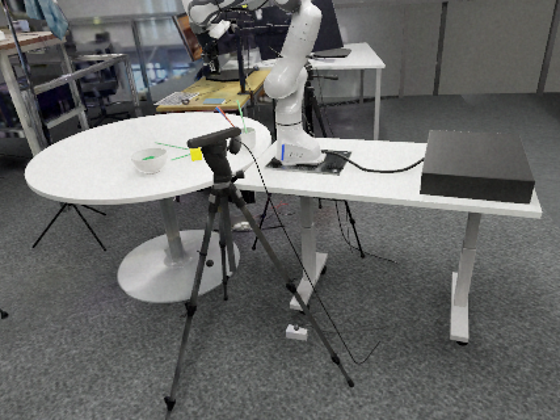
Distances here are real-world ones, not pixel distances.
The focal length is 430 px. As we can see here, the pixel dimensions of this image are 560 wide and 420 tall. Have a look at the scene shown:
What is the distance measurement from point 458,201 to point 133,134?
1.747 m

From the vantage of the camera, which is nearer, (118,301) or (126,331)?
(126,331)

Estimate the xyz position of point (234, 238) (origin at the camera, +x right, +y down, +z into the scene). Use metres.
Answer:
(-0.294, 0.181, 2.782)

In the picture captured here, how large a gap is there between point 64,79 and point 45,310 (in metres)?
1.785

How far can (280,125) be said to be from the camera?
1822 mm

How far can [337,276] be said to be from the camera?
2366 millimetres

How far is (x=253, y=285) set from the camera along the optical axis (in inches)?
92.28

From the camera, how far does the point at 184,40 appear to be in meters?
3.463

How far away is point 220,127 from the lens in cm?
241.7

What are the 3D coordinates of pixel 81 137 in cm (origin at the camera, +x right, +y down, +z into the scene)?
(-111.1, -40.8, 243.6)

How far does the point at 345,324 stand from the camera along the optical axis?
203.9 cm

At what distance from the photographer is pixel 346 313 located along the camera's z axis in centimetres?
210.8

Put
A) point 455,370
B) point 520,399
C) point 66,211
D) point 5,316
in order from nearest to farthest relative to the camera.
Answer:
1. point 520,399
2. point 455,370
3. point 5,316
4. point 66,211

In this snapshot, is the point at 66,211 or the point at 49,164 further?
the point at 66,211

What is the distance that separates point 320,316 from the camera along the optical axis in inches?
82.53

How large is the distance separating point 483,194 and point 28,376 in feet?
6.553

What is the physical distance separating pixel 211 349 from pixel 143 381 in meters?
0.310
